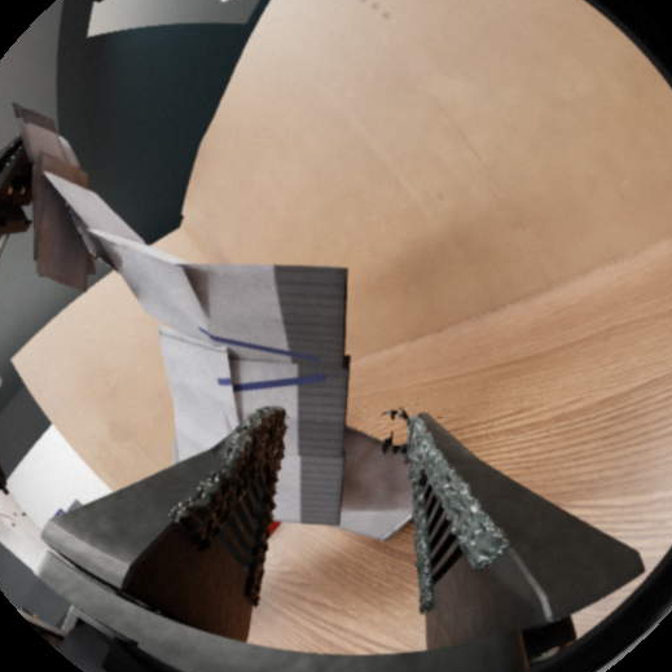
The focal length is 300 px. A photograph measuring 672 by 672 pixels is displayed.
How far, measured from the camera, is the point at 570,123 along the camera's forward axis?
23.8cm

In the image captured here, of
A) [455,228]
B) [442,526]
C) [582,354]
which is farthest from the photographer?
[455,228]

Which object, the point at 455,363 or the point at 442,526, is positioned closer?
the point at 442,526

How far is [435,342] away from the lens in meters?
0.591

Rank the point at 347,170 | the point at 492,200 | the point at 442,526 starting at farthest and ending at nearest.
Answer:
the point at 347,170 → the point at 492,200 → the point at 442,526

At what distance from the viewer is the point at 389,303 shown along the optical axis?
0.650 metres

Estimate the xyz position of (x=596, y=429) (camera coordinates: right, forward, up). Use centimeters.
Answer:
(24.3, 19.6, -9.1)

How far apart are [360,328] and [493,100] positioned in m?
0.588

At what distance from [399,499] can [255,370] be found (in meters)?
0.202

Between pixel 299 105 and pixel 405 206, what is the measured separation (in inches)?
11.07

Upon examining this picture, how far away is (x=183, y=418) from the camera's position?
0.769ft

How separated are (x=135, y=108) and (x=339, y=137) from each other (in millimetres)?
992

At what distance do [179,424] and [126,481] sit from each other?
0.723m

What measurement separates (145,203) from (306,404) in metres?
1.441

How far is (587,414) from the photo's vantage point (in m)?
0.216

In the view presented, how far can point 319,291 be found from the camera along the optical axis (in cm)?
13.6

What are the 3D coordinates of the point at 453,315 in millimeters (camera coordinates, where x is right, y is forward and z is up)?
(237, 570, 41)

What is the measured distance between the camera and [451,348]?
525 mm

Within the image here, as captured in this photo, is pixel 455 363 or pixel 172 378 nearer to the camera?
pixel 172 378

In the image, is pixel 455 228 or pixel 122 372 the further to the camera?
pixel 122 372

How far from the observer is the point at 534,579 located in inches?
0.95

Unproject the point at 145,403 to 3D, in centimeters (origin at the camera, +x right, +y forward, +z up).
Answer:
(-57.4, 76.4, -20.7)

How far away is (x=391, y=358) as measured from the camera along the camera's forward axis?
0.691m
